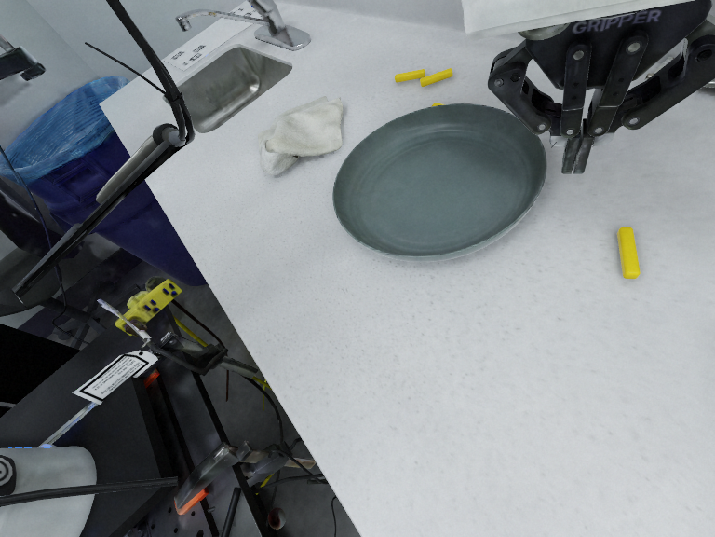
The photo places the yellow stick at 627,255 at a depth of 12.0 inches.
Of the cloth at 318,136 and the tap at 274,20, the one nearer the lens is the cloth.
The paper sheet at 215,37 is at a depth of 40.7 inches.
